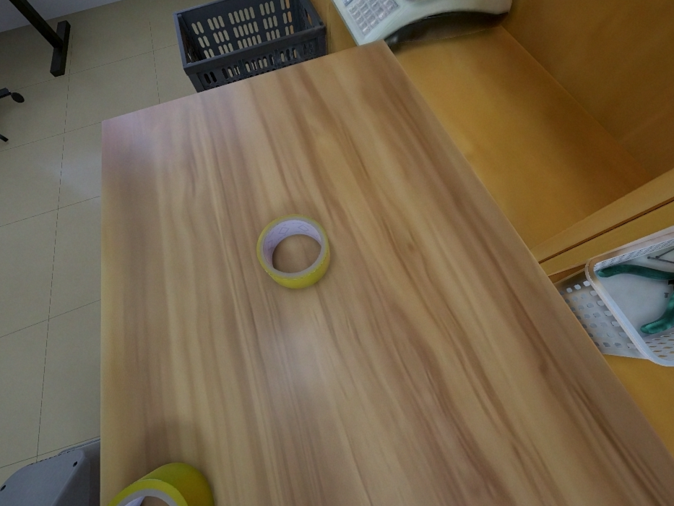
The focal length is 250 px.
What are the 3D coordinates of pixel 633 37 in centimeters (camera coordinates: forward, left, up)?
(43.4, -46.3, 33.8)

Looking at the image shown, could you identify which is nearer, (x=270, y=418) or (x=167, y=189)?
(x=270, y=418)

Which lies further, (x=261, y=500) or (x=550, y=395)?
(x=550, y=395)

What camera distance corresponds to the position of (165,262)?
367 millimetres

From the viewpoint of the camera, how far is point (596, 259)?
1.042 feet

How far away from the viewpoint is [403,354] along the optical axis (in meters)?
0.314

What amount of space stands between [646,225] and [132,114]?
2.534ft

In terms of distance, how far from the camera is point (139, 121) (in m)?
0.481

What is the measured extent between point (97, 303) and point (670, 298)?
5.748 ft

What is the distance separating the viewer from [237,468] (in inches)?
10.62

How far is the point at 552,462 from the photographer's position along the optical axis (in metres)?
0.272

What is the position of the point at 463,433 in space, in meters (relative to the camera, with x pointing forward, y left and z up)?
(0.283, -0.139, -0.201)

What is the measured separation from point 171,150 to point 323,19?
2.688 feet

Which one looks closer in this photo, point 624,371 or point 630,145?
point 624,371

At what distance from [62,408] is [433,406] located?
4.804ft

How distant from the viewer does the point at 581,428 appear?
11.19 inches

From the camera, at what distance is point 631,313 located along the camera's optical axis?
14.59 inches
